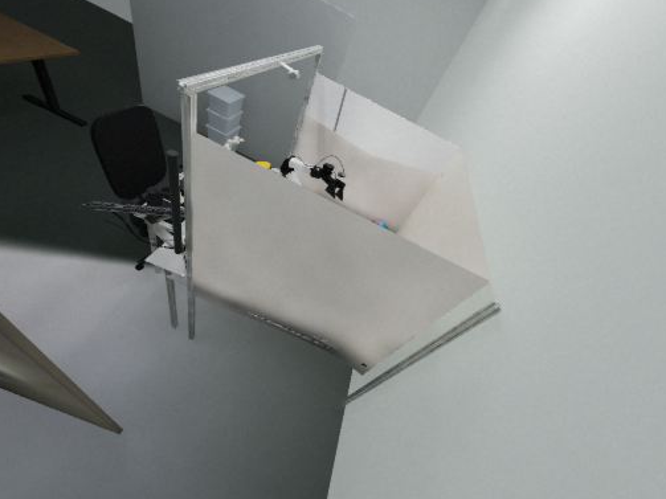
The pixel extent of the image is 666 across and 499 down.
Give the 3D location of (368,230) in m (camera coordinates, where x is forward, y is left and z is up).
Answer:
(0.890, -0.119, 0.062)

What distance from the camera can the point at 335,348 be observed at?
60.41 inches

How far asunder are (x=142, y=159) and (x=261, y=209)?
141.9 cm

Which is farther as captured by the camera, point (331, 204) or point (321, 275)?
point (321, 275)

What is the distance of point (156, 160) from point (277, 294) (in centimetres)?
146.2

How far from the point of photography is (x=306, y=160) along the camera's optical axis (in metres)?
2.141

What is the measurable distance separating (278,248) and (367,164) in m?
1.251

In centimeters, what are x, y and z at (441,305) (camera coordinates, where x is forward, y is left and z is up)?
(102.1, -41.5, -21.2)

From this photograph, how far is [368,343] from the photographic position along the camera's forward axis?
1372 millimetres

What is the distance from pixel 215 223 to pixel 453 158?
63.42 inches

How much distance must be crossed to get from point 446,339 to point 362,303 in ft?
1.202

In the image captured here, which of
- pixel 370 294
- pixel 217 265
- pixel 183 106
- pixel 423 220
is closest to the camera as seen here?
pixel 183 106

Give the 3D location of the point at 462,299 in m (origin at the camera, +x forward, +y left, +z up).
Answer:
(0.972, -0.473, -0.183)

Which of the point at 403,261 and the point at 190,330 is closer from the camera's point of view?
the point at 403,261

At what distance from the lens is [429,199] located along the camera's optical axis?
75.61 inches

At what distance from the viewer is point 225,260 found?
1222 millimetres

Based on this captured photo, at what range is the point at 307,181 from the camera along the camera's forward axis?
2267 mm

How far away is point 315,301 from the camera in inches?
49.93

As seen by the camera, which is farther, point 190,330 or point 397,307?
point 190,330

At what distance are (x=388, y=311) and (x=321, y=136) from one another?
1424 millimetres

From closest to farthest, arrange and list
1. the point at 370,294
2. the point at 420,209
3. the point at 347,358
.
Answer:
the point at 370,294
the point at 347,358
the point at 420,209

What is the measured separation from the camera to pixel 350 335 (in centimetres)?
139.5

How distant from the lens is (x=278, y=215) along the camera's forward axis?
3.138 feet
